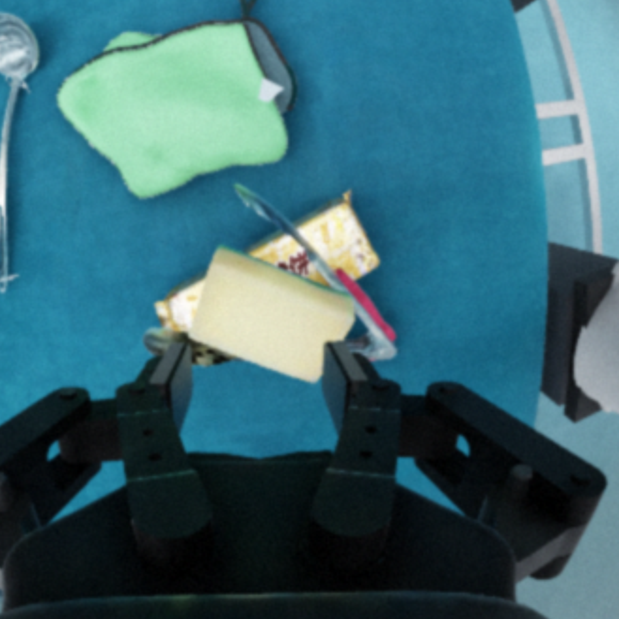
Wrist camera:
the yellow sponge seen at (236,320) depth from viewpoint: 28.0 cm
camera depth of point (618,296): 36.6 cm
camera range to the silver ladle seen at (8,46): 25.4 cm
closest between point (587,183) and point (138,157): point (138,157)
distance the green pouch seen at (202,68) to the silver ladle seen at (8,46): 20.1 cm
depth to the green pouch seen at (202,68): 27.8 cm
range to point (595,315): 38.3 cm
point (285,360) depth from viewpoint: 30.0 cm
